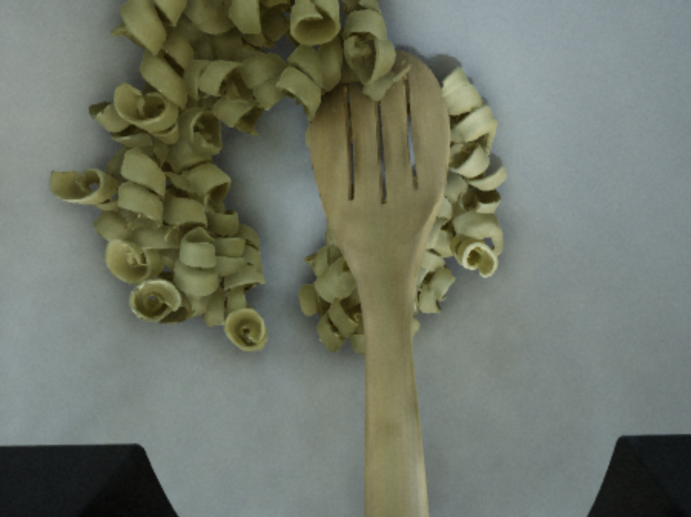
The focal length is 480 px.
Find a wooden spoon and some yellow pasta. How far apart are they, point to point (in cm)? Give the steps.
Wooden spoon: pixel (393, 246), depth ≈ 18.7 cm
Yellow pasta: pixel (165, 121), depth ≈ 20.1 cm
Offset across the image ≈ 11.0 cm
Depth offset = 20.1 − 18.7 = 1.4 cm
Straight-line distance = √(offset across the image² + depth offset²) = √(11.0² + 1.4²) = 11.1 cm
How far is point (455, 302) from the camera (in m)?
0.235
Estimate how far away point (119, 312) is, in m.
0.217
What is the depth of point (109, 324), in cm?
21.3
